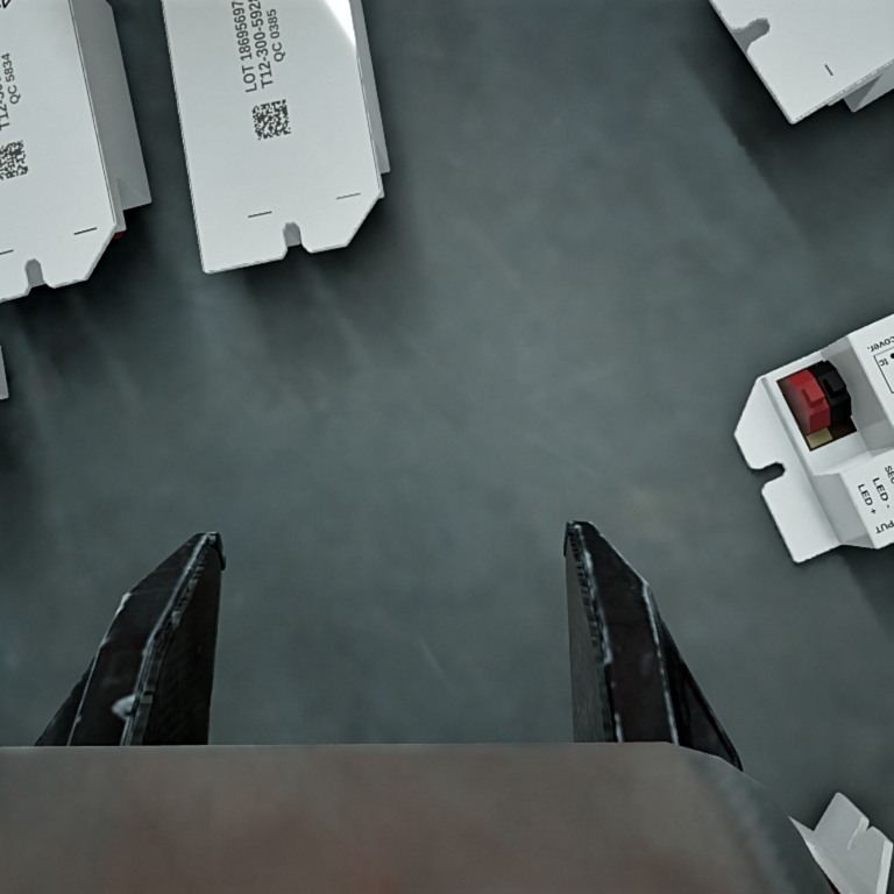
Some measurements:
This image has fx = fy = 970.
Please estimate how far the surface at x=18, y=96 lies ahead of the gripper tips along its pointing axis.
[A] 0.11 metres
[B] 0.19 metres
A
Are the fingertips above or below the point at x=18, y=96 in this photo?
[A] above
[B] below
B
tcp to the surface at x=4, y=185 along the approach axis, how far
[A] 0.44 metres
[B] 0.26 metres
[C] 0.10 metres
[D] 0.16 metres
C
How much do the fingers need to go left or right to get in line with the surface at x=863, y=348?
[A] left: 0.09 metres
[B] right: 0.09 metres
B
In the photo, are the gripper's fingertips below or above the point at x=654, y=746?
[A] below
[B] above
B
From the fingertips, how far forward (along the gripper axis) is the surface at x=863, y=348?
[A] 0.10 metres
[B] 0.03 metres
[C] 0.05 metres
C
